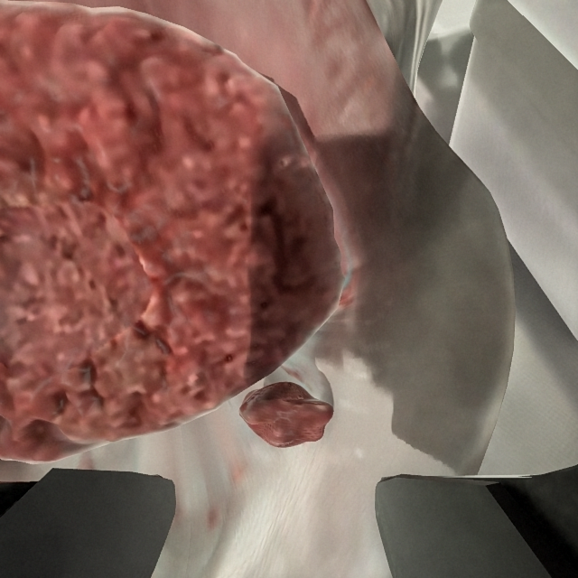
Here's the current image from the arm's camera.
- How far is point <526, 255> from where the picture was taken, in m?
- 0.204 meters or so.
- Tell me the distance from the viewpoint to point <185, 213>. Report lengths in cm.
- Estimated at 10.8 centimeters.
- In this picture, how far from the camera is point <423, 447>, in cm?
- 10.9 centimeters or so.
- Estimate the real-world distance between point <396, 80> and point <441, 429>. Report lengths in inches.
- Looks like 5.1 inches.
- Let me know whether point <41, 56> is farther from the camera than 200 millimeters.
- No.
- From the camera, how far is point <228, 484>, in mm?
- About 157 millimeters.
